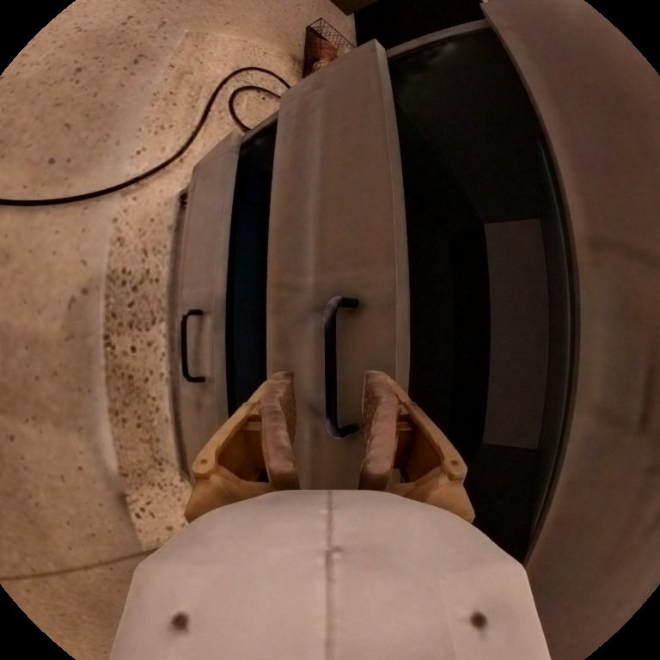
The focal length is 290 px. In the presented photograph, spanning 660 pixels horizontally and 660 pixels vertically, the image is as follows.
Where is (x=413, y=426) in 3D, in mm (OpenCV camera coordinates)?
(34, 40, 110)

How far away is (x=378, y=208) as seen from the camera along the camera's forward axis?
0.626 feet

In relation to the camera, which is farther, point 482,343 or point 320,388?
point 482,343

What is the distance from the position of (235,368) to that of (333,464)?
0.315 metres

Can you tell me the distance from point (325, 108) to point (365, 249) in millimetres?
163

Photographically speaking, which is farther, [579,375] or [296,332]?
[296,332]

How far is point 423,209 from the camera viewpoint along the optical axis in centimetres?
51.5

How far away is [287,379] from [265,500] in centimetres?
9.1

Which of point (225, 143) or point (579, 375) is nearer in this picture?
point (579, 375)

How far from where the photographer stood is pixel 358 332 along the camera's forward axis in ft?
0.667

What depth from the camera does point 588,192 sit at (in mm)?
101

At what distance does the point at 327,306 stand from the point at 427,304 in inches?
14.88

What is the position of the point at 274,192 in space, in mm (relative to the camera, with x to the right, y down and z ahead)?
(-57, -140, 267)

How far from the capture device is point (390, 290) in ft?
0.612

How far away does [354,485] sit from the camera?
0.206 m

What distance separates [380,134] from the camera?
0.611 ft

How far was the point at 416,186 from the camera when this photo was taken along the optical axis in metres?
0.431
